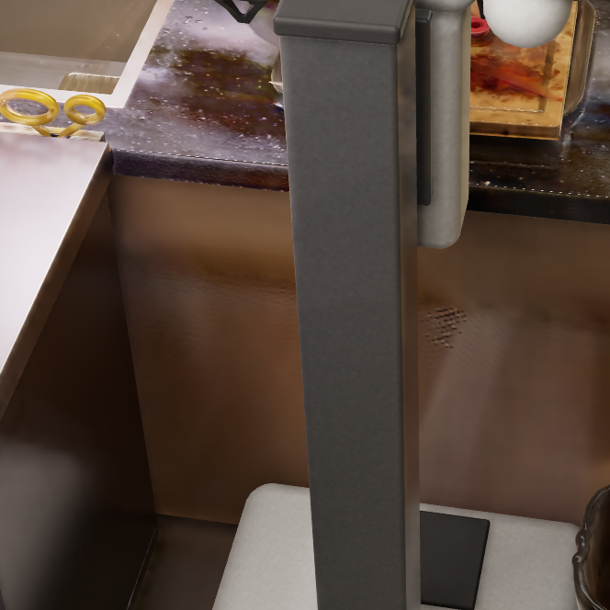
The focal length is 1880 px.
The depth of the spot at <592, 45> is eight feet.
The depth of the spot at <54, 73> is nine feet.
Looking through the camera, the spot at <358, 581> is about seven feet away.
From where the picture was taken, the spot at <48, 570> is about seven feet away.
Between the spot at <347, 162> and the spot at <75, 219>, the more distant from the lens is the spot at <75, 219>.
